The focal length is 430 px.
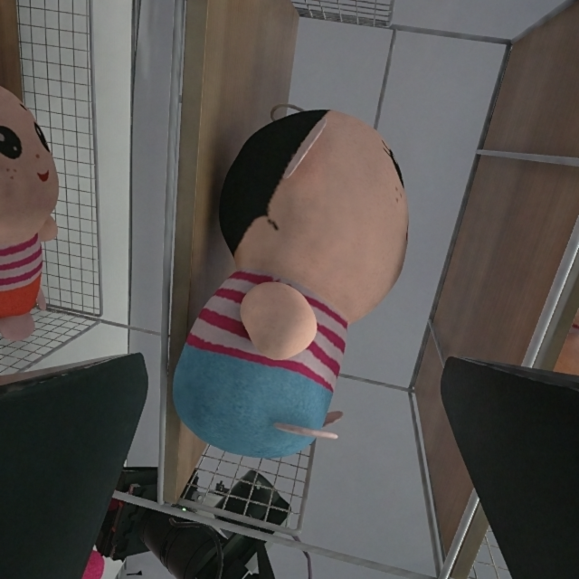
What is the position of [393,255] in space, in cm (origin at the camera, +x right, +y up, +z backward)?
(4.8, 1.6, -19.9)

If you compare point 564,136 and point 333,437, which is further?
point 564,136

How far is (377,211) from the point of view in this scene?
180mm

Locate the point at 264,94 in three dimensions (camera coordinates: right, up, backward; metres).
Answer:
(-0.016, 0.122, -0.270)

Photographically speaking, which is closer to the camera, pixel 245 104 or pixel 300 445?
pixel 300 445

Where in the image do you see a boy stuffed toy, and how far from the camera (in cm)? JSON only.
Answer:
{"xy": [247, 380], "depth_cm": 17.5}

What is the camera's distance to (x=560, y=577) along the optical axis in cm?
7.0

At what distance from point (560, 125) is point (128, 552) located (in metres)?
0.554

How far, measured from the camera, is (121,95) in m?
0.555

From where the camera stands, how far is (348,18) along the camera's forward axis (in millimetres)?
321

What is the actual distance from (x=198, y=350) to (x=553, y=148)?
194mm

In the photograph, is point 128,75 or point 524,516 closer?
point 524,516

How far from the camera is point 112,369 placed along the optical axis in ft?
0.316

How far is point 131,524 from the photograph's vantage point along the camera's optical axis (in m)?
0.483

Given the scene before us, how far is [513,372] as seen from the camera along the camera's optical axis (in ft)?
0.283

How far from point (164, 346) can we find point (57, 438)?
0.144 metres

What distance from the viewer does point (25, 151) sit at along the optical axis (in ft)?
0.927

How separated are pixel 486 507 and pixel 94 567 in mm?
671
